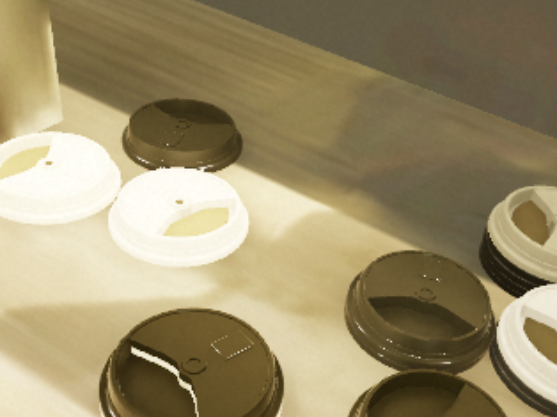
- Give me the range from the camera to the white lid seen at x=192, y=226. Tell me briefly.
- Approximately 18.5 inches.
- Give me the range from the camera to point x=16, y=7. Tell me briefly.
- Approximately 19.9 inches.
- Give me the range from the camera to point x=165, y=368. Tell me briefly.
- Approximately 14.2 inches.
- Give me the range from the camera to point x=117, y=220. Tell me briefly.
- Approximately 18.4 inches.
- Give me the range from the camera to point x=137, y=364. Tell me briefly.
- Approximately 14.2 inches.
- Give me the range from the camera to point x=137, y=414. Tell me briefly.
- Approximately 12.7 inches.
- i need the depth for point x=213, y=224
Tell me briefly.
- Close to 18.6 inches.
